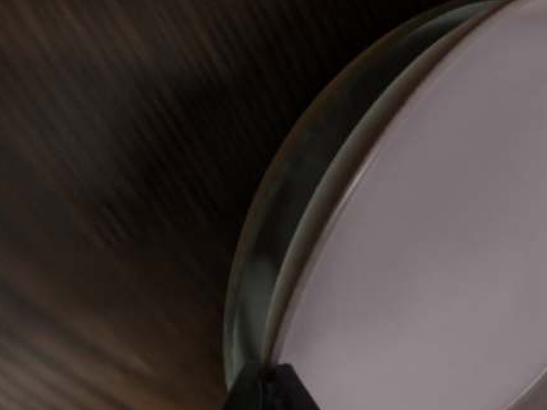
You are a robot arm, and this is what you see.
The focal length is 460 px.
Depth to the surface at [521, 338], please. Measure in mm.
approx. 153 mm
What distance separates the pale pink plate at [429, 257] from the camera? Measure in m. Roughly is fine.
approx. 0.11 m
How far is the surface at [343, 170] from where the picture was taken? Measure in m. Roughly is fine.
approx. 0.08 m
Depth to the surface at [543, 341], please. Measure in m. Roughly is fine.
approx. 0.16 m
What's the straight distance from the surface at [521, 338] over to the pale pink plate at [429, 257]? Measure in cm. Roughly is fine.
approx. 8 cm
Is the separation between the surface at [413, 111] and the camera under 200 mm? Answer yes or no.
yes
